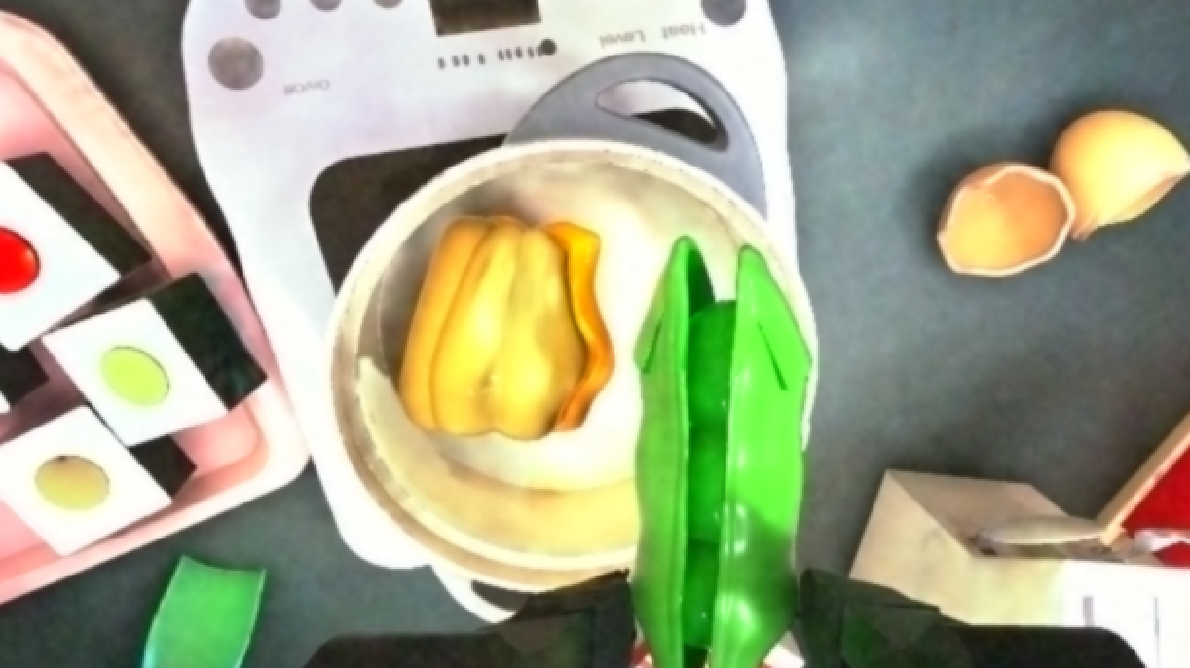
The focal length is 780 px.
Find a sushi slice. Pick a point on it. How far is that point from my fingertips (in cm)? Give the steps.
Where the fingertips would meet: at (716, 609), depth ≈ 15.8 cm
Sushi slice: at (71, 476), depth ≈ 22.6 cm
Forward = object depth - fingertip depth = 22.6 - 15.8 = 6.8 cm
Right of the fingertips ≈ -18.5 cm
Down from the fingertips ≈ -1.8 cm
Distance = √(forward² + right² + down²) = √(6.8² + (-18.5)² + (-1.8)²) = 19.8 cm
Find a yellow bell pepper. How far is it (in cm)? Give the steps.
Location: (460, 382)
Opposite edges: (483, 434), (519, 225)
Size in the image = √((519 - 483)² + (434 - 225)²) = 212 px
Physical size ≈ 5.1 cm
Depth = focal length · physical size / size in the image = 780 · 5.1 / 212 = 18.8 cm
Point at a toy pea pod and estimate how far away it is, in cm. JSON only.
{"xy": [669, 487], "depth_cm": 14.5}
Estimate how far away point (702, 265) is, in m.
0.150
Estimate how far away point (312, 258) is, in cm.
21.1
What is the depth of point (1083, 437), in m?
0.342
